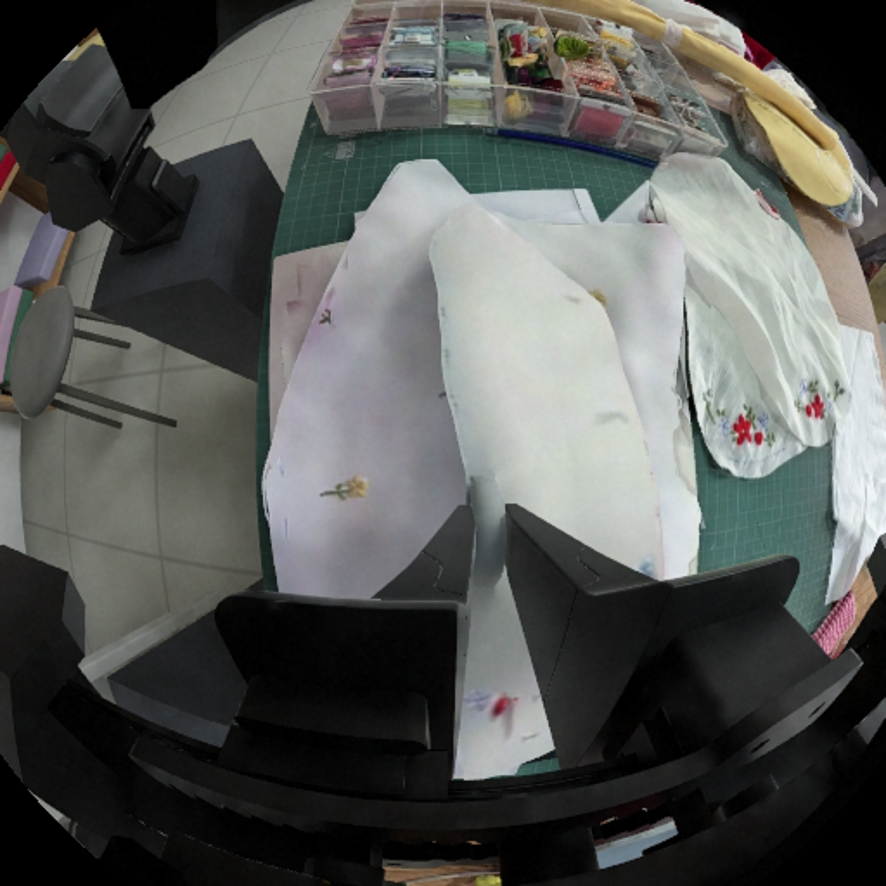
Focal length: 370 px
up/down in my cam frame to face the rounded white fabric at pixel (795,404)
up
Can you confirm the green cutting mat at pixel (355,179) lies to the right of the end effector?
no
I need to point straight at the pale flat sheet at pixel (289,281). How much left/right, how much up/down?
9.9 centimeters left; 8.5 centimeters up
